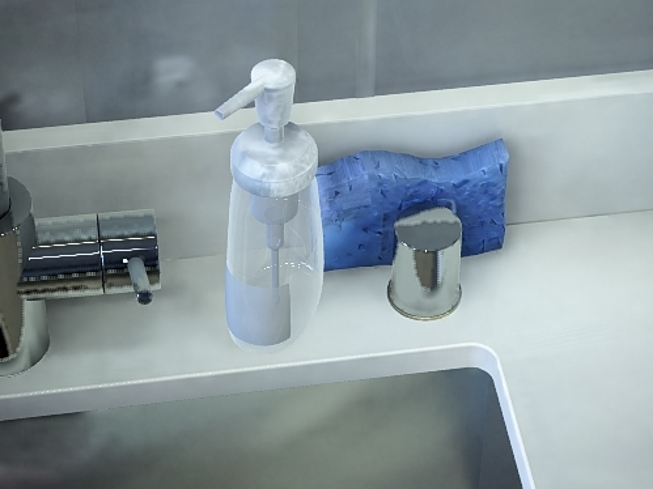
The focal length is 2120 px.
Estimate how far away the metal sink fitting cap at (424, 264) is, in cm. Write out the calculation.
Real span ≈ 7.0 cm
Edge pixels: (424, 203), (424, 321)
Apparent span = 321 − 203 = 118 px
Depth = focal length × real span / apparent span = 2120 × 7.0 / 118 = 125.8 cm
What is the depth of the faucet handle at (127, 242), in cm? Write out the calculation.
Real span ≈ 4.5 cm
Edge pixels: (125, 210), (132, 291)
Apparent span = √((132 − 125)² + (291 − 210)²) = 81 px
Depth = focal length × real span / apparent span = 2120 × 4.5 / 81 = 117.8 cm
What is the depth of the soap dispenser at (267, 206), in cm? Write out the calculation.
Real span ≈ 5.1 cm
Edge pixels: (229, 208), (319, 204)
Apparent span = √((319 − 229)² + (208 − 204)²) = 90 px
Depth = focal length × real span / apparent span = 2120 × 5.1 / 90 = 120.1 cm
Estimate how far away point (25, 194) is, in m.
1.15
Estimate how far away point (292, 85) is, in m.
1.12
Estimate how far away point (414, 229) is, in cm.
122.1
